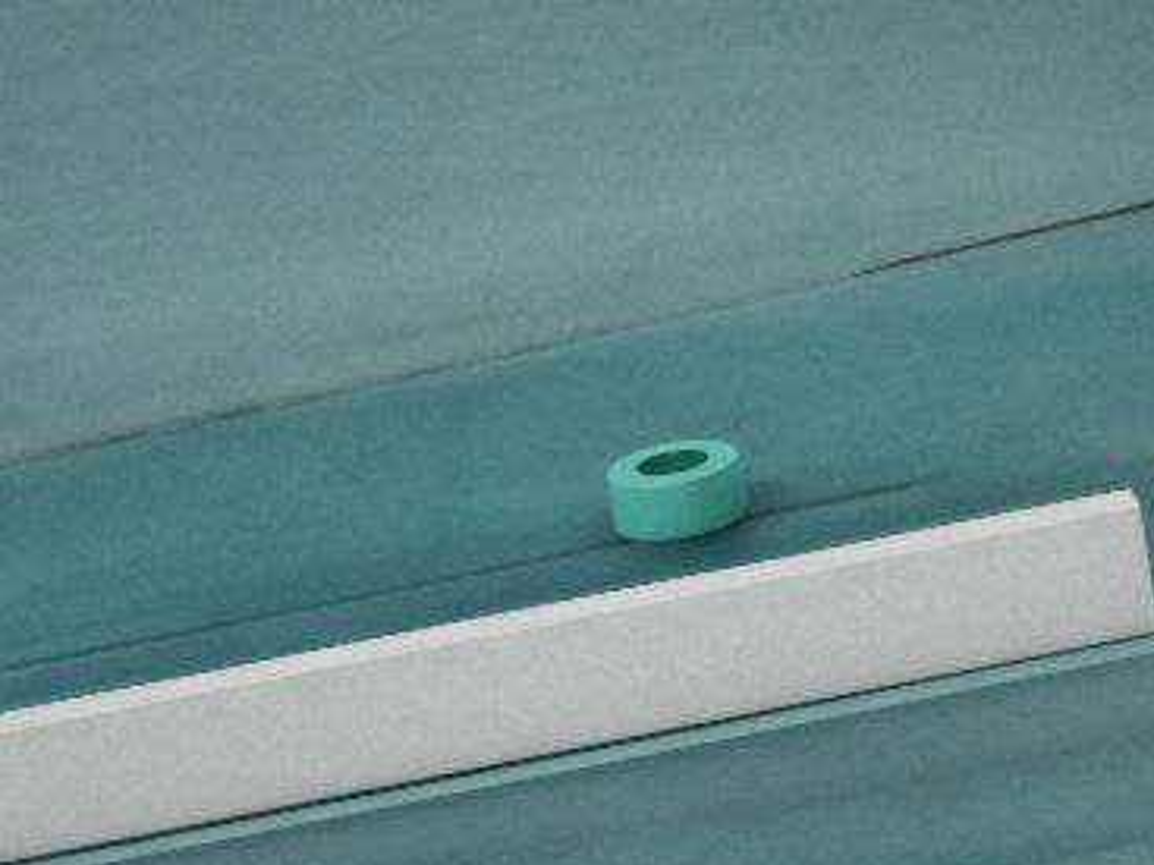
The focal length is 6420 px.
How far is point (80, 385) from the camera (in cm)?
225.5
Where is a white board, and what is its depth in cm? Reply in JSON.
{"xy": [639, 649], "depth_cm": 187.7}
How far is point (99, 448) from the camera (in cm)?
225.6
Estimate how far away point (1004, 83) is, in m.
2.30
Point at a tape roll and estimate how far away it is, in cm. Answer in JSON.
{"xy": [668, 473], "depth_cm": 208.5}
